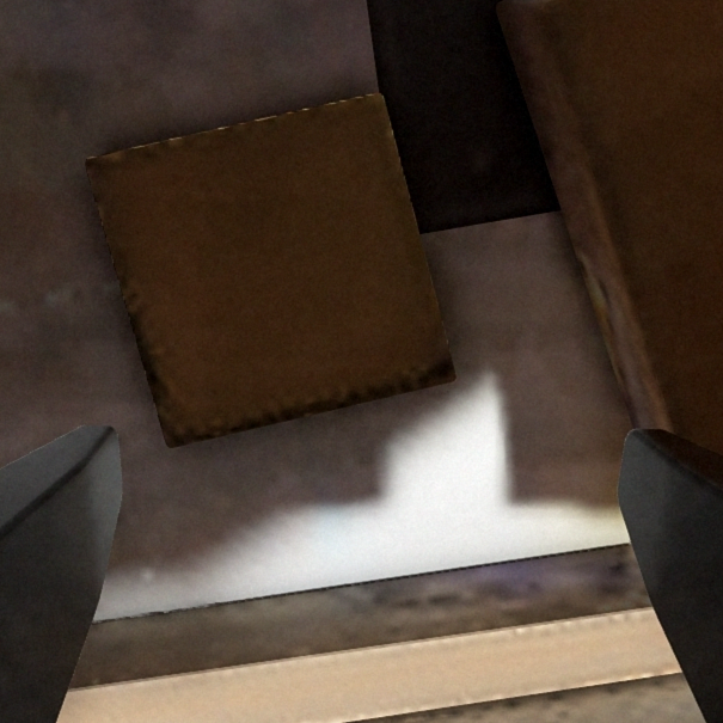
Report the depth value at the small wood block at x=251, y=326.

Maybe 5.1 in.

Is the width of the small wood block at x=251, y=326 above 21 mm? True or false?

true

